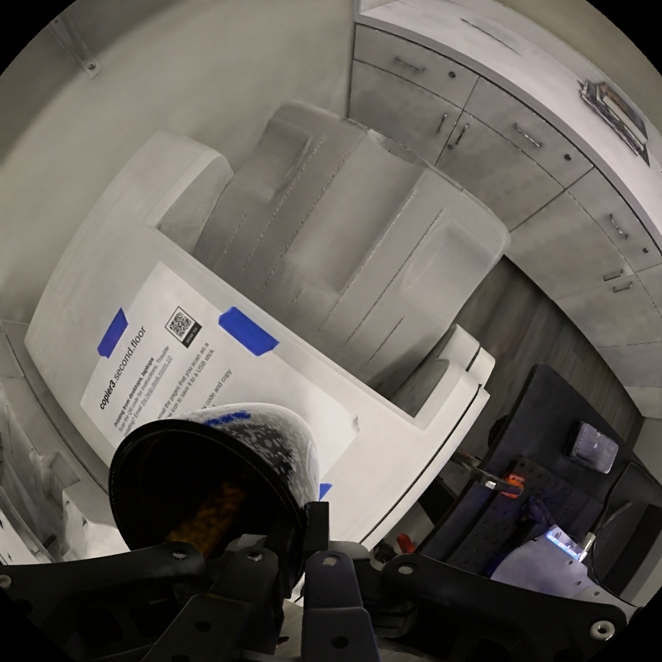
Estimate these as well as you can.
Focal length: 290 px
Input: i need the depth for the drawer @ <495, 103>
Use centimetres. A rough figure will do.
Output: About 59 cm from the camera.
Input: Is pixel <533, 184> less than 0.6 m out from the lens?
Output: no
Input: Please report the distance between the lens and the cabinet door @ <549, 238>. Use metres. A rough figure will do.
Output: The depth is 0.91 m.
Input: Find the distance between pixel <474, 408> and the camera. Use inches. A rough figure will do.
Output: About 10 in from the camera.
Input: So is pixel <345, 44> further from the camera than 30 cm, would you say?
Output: yes
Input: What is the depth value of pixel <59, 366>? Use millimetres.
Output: About 263 mm from the camera.
